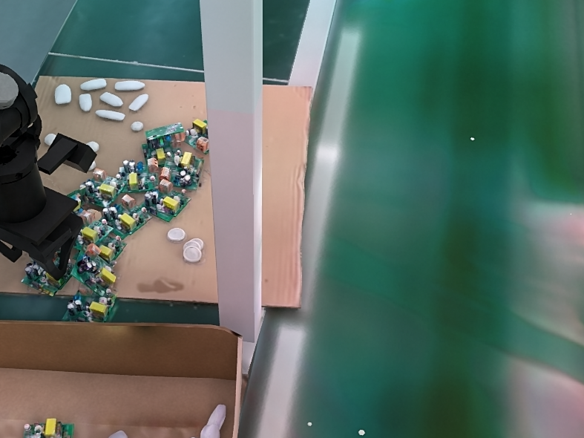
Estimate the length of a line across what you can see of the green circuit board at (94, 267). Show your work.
True span ~ 4.8 cm
Edges: (78, 256), (114, 282)
Span in the image = sqrt((114 - 78)**2 + (282 - 256)**2) = 44 px
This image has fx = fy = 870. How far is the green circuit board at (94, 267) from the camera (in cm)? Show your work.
Depth = focal length * true span / span in the image = 870 * 4.8 / 44 = 94.9 cm
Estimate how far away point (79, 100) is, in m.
1.160
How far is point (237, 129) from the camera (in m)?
0.690
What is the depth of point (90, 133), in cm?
112.9
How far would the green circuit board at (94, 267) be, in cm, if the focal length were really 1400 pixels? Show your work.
Depth = focal length * true span / span in the image = 1400 * 4.8 / 44 = 152.7 cm
